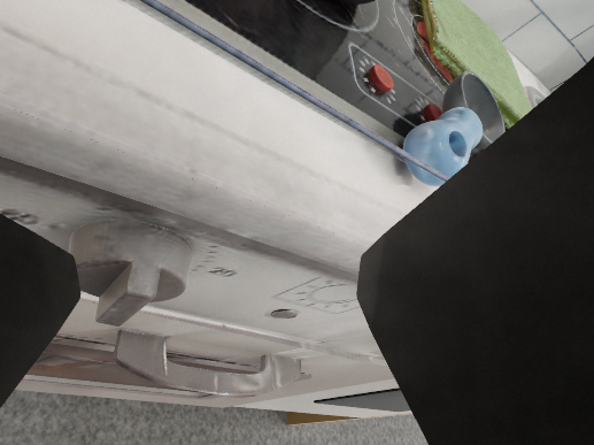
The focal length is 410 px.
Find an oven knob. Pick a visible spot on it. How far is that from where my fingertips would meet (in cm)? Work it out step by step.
Where the fingertips would meet: at (218, 274), depth ≈ 10.0 cm
Oven knob: at (116, 275), depth ≈ 13.3 cm
Forward = object depth − fingertip depth = 13.3 − 10.0 = 3.3 cm
Right of the fingertips ≈ -3.5 cm
Down from the fingertips ≈ 0.5 cm
Distance = √(forward² + right² + down²) = √(3.3² + (-3.5)² + 0.5²) = 4.8 cm
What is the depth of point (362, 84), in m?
0.162
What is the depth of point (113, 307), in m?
0.132
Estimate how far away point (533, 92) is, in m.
0.351
